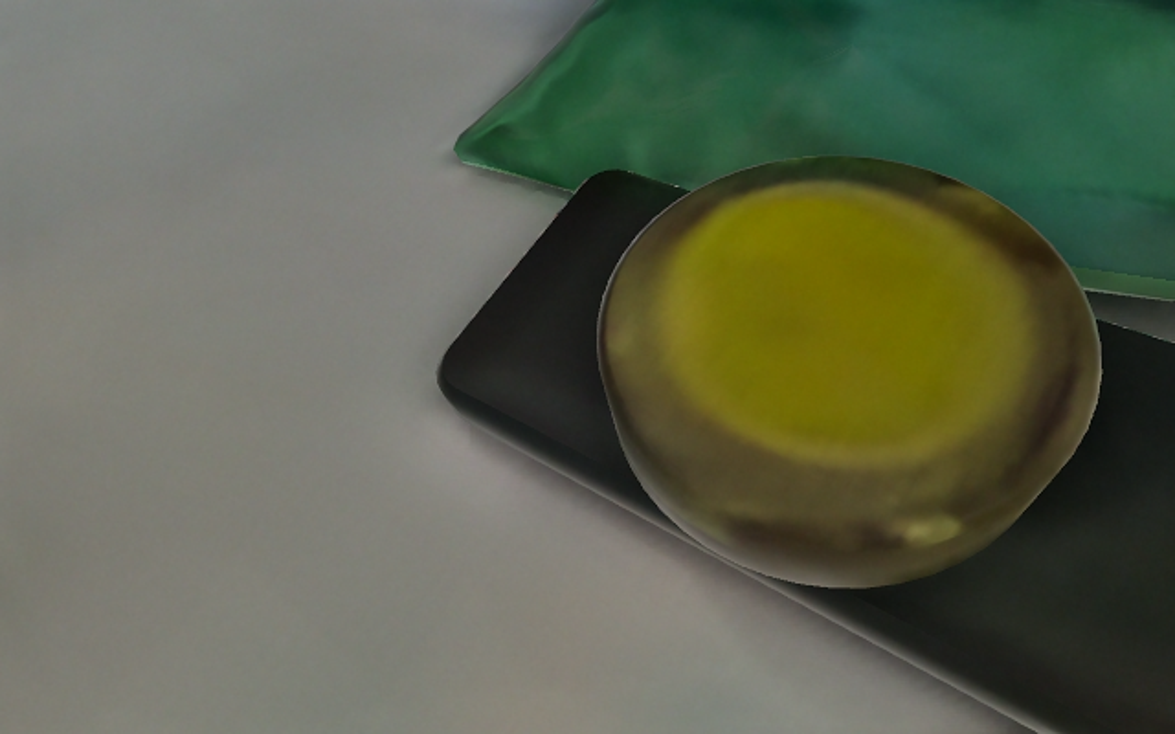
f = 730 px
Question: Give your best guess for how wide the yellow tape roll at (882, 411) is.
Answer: It's about 0.067 m across.

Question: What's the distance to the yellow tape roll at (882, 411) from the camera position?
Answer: I'd estimate 0.098 m.

